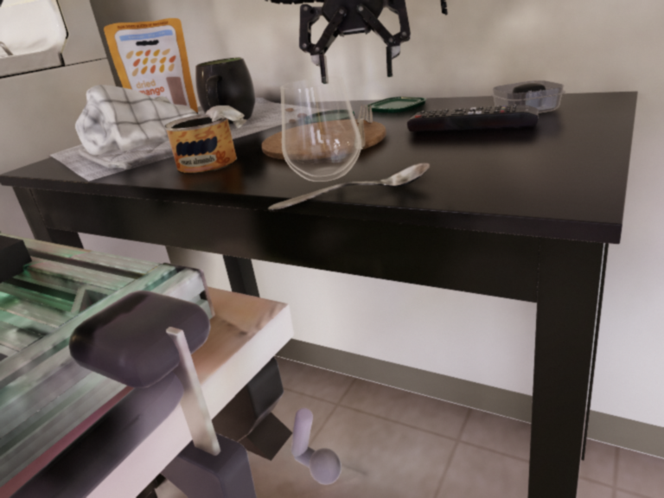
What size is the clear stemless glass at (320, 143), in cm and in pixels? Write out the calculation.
True size ≈ 12.3 cm
Opposite edges: (310, 77), (327, 180)
Apparent size = √((327 − 310)² + (180 − 77)²) = 104 px
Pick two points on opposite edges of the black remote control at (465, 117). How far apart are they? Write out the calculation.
True size ≈ 17.0 cm
Opposite edges: (408, 120), (537, 115)
Apparent size = √((537 − 408)² + (120 − 115)²) = 129 px
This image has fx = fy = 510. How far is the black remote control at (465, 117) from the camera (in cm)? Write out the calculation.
Distance = focal length × true size ÷ apparent size = 510 × 17.0 ÷ 129 = 67.2 cm
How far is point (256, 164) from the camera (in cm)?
68.8
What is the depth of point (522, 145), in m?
0.609
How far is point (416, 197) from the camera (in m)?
0.504
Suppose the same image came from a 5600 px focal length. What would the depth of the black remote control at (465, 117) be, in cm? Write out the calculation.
Distance = focal length × true size ÷ apparent size = 5600 × 17.0 ÷ 129 = 738.0 cm
